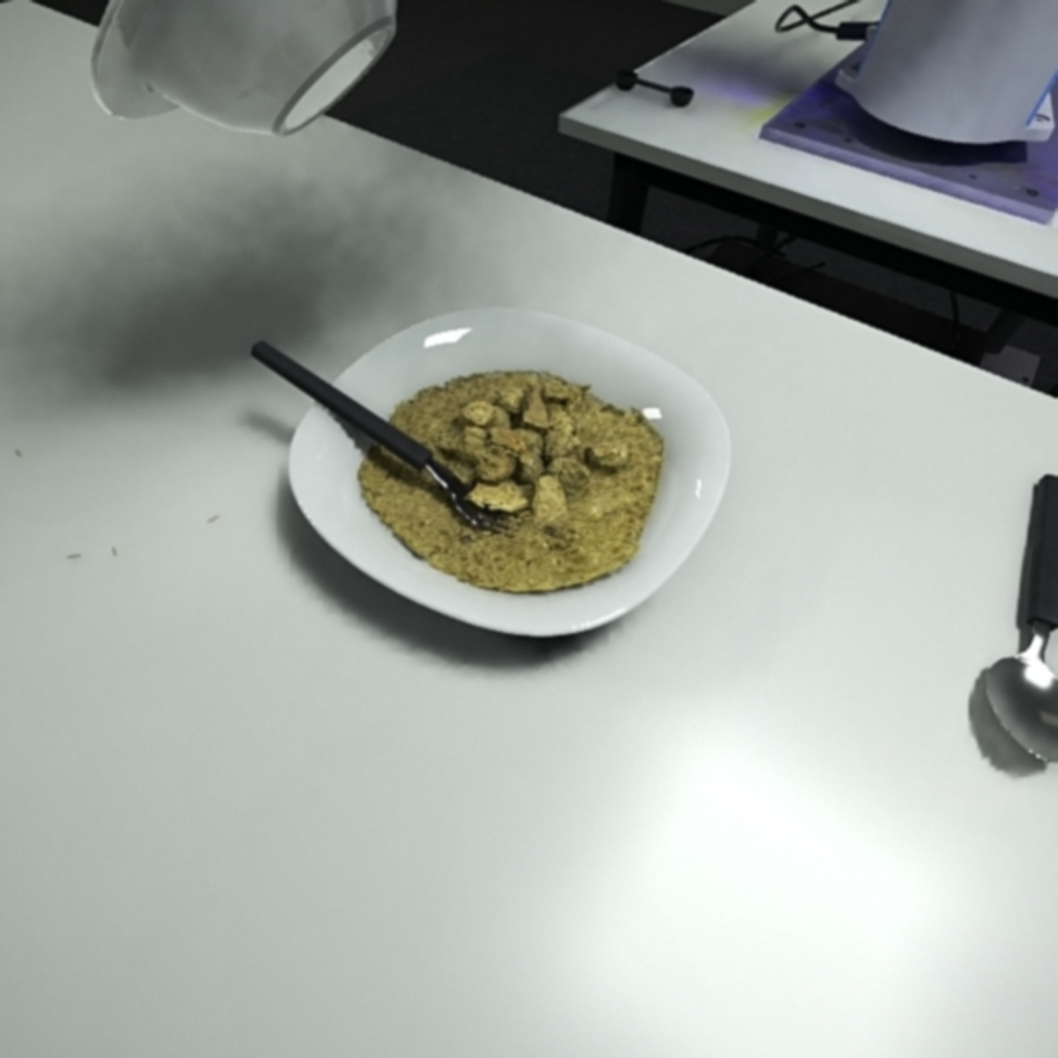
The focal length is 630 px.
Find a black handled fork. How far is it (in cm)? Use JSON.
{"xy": [362, 420], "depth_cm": 32.8}
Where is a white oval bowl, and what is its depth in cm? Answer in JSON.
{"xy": [615, 371], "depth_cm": 37.4}
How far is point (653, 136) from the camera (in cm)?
59.3
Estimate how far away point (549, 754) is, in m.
0.271
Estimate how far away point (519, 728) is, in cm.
27.8
